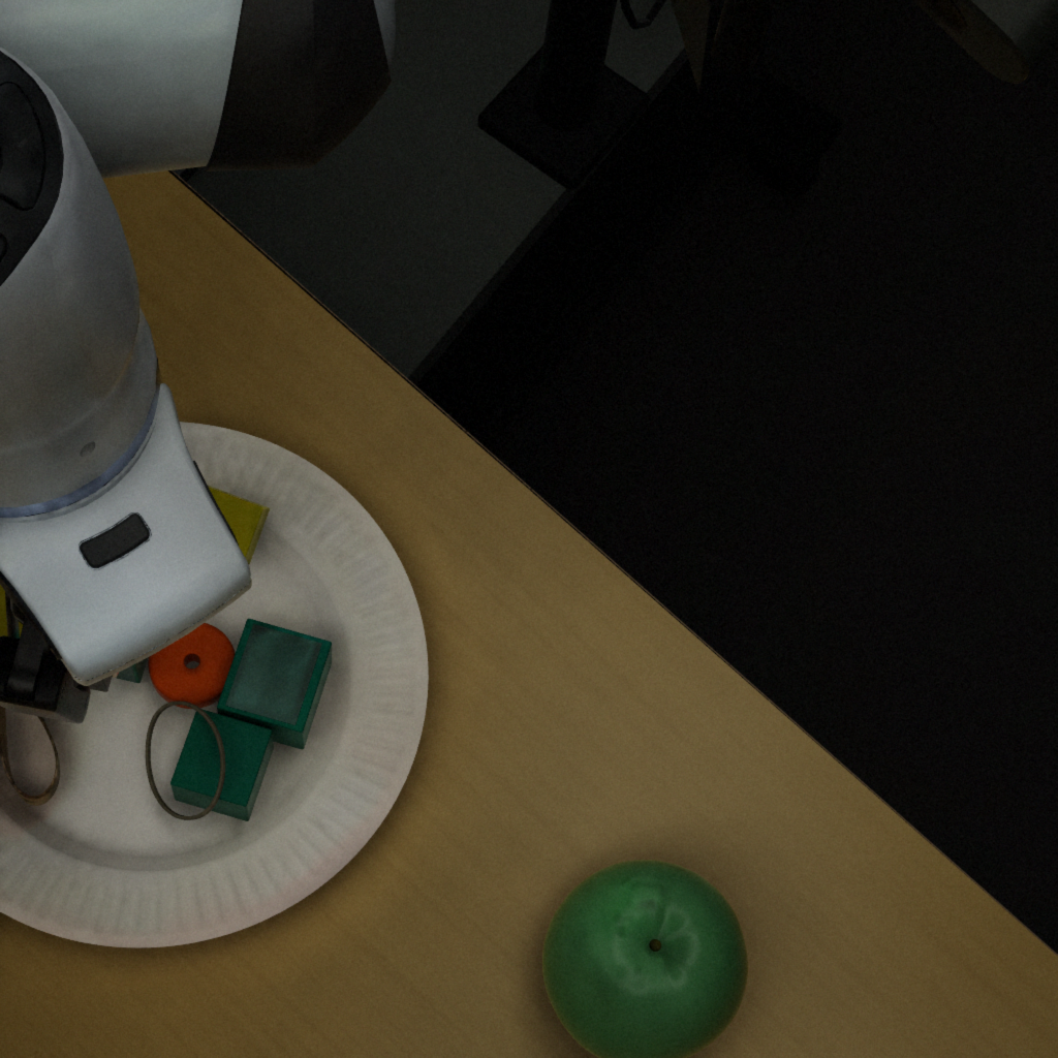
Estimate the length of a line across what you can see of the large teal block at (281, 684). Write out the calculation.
Actual span: about 3.9 cm
Opposite edges: (230, 668), (320, 697)
Span in pixels = sqrt((320 - 230)^2 + (697 - 668)^2) = 95 px
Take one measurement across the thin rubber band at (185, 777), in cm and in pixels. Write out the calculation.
Actual span: about 4.7 cm
Opposite edges: (185, 701), (185, 820)
Span in pixels = 820 - 701 = 119 px
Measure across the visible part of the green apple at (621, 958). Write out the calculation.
Actual span: about 7.8 cm
Opposite edges: (542, 958), (747, 958)
Span in pixels = 747 - 542 = 205 px
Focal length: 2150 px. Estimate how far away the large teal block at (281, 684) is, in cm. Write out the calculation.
Distance from the camera = focal length * actual span / span in pixels = 2150 * 3.9 / 95 = 88.3 cm
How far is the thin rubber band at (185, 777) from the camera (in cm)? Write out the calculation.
Distance from the camera = focal length * actual span / span in pixels = 2150 * 4.7 / 119 = 84.9 cm
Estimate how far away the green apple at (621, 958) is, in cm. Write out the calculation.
Distance from the camera = focal length * actual span / span in pixels = 2150 * 7.8 / 205 = 81.8 cm
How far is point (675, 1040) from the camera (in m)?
0.806
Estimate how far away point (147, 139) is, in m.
0.620
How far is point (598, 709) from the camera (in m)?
0.911
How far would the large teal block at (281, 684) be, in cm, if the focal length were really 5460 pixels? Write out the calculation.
Distance from the camera = focal length * actual span / span in pixels = 5460 * 3.9 / 95 = 224.1 cm
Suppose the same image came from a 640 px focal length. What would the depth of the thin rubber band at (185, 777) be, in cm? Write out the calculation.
Distance from the camera = focal length * actual span / span in pixels = 640 * 4.7 / 119 = 25.3 cm
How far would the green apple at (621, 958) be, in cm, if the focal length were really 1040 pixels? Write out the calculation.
Distance from the camera = focal length * actual span / span in pixels = 1040 * 7.8 / 205 = 39.6 cm
